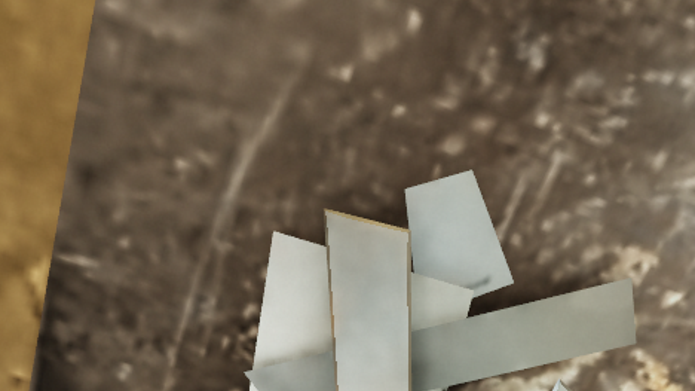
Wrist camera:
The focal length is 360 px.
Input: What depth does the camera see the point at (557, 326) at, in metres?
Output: Approximately 0.123m
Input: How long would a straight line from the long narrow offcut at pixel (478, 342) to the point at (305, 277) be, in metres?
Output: Approximately 0.066m
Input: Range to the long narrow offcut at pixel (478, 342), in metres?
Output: Approximately 0.125m
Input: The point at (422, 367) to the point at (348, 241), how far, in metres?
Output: Approximately 0.054m
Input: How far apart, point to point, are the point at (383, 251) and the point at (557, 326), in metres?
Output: Approximately 0.067m
